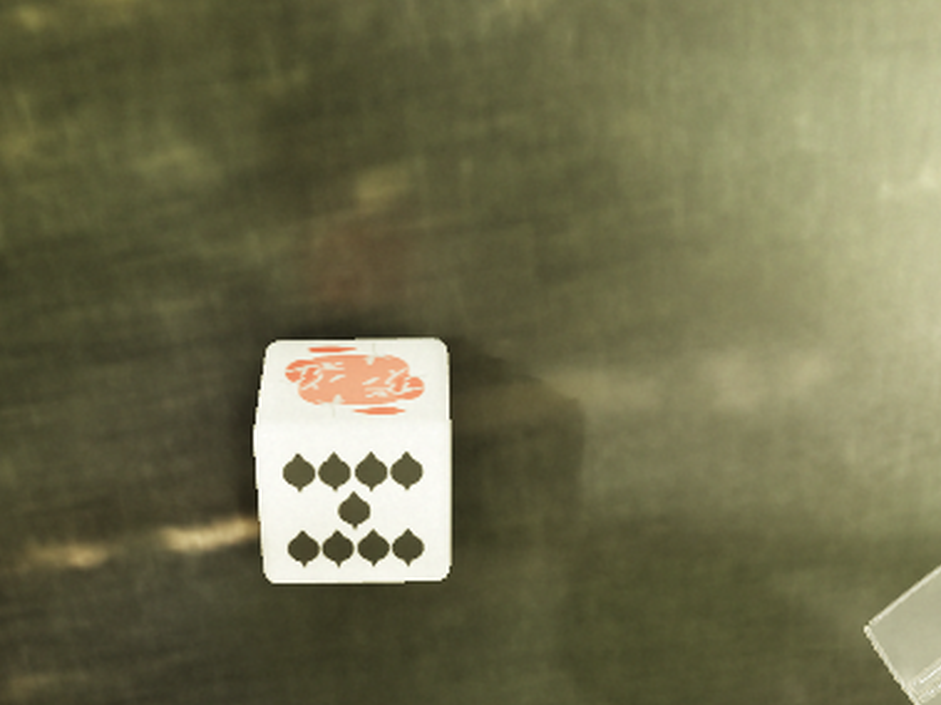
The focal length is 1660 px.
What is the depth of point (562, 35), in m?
0.132
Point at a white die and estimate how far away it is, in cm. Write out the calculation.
Position in the image: (328, 480)
Endpoints: (350, 340), (354, 580)
Apparent span = √((354 − 350)² + (580 − 340)²) = 240 px
Real span ≈ 2.1 cm
Distance from the camera = focal length × real span ÷ apparent span = 1660 × 2.1 ÷ 240 = 14.5 cm
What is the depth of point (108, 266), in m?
0.143
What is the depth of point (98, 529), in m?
0.159
